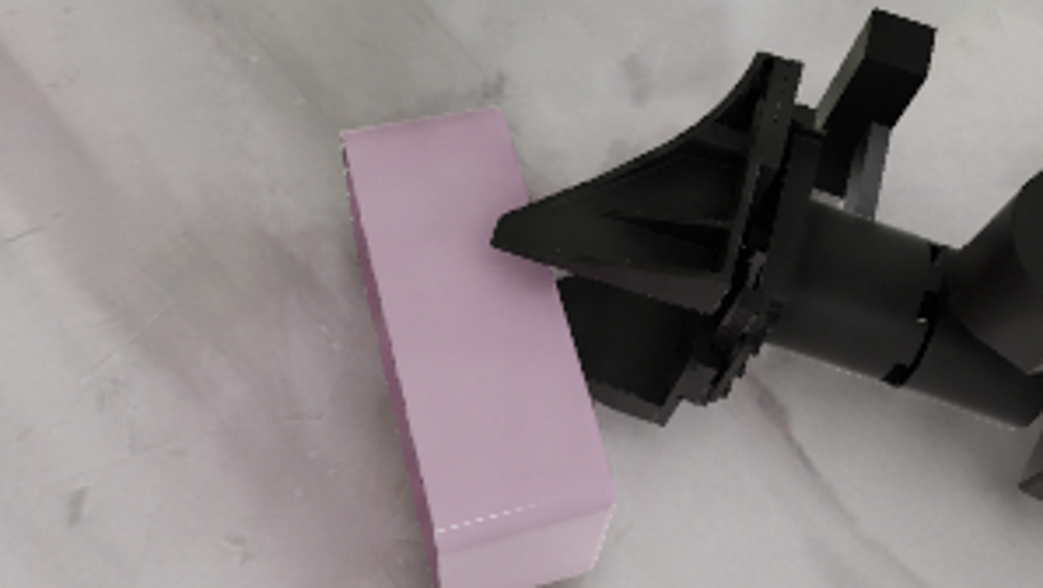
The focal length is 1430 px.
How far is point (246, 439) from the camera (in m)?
0.584
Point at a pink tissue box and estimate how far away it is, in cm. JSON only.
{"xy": [516, 435], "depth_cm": 47.0}
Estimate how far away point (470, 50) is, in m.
0.671
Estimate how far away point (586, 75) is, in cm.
66.4
